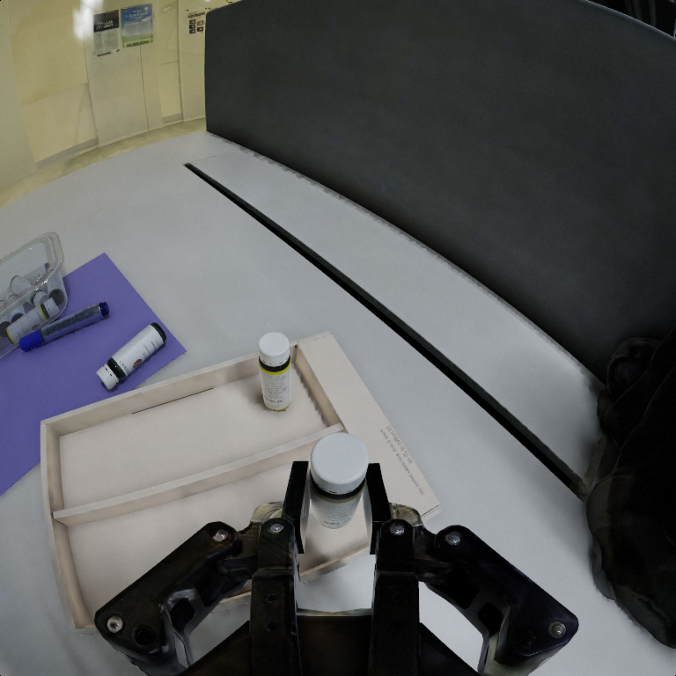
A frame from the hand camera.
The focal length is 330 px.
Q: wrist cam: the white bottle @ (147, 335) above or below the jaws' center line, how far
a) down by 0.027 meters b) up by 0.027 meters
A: b) up by 0.027 meters
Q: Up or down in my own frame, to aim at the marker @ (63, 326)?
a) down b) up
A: b) up
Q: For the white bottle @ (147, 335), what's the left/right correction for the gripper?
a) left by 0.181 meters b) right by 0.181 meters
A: a) left by 0.181 meters
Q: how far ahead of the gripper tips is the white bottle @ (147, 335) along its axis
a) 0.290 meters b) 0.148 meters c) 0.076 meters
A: b) 0.148 meters
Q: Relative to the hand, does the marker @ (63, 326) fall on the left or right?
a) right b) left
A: b) left
